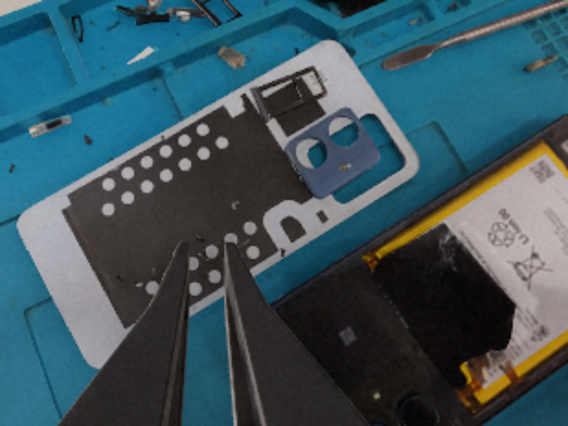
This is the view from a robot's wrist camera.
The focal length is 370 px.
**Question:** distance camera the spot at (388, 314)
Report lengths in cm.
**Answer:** About 15.4 centimeters.

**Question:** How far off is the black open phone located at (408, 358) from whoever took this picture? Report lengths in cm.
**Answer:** About 15.2 centimeters.

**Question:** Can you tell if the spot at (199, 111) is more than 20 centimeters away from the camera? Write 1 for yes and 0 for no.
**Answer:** 0

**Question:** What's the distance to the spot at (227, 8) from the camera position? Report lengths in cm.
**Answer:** About 17.4 centimeters.

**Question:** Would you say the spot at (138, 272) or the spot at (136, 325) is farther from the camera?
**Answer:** The spot at (138, 272).

